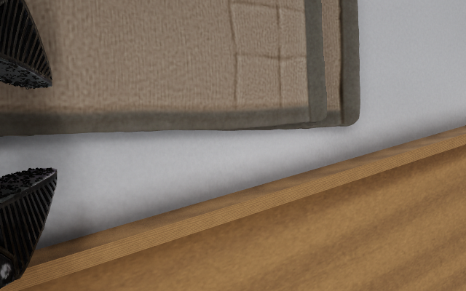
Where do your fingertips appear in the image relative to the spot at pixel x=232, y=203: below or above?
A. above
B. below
A. above

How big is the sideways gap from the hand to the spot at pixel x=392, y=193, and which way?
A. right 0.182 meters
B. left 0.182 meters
A. right 0.182 meters

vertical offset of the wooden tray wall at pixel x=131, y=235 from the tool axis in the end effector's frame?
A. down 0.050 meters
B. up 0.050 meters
A. down 0.050 meters

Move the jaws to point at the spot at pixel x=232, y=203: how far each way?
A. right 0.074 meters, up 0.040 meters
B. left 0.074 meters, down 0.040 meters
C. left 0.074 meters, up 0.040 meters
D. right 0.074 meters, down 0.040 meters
D. right 0.074 meters, down 0.040 meters

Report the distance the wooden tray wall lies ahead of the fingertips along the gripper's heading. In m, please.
0.026 meters

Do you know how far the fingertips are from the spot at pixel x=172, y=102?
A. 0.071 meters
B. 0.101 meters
A. 0.071 meters

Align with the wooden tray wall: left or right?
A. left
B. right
B. right

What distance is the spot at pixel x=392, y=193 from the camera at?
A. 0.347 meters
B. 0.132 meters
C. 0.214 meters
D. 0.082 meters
A. 0.347 meters

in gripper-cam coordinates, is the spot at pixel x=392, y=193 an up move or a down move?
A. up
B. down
B. down

